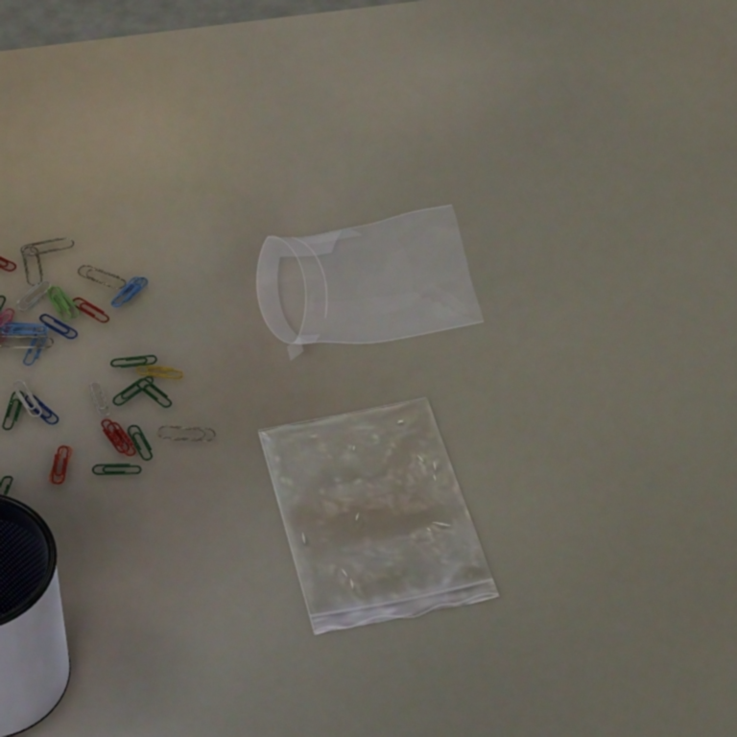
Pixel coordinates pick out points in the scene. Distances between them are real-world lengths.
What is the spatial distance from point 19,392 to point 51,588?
21.7cm

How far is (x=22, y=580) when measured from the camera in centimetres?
129.0

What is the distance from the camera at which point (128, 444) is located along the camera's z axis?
54.79 inches

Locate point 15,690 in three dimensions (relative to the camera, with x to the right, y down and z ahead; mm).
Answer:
(-175, 160, 1239)

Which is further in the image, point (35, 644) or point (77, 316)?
point (77, 316)

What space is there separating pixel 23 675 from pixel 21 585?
7.3 centimetres

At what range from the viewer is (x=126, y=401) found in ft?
4.63

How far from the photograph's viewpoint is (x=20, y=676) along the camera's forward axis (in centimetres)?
123.3

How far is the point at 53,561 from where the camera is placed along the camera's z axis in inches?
47.87

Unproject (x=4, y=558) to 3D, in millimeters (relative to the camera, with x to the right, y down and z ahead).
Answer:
(-187, 98, 1281)

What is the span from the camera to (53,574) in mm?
1213

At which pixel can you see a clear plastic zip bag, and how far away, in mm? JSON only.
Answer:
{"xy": [361, 471], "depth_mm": 1382}

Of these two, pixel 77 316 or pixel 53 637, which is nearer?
pixel 53 637

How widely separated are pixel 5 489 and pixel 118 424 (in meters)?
0.08

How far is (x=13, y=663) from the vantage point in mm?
1222

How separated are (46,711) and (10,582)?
0.07m

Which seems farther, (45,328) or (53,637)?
(45,328)

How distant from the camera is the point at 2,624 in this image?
1193 mm

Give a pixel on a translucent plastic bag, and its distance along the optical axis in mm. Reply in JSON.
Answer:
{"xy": [390, 286], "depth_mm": 1442}
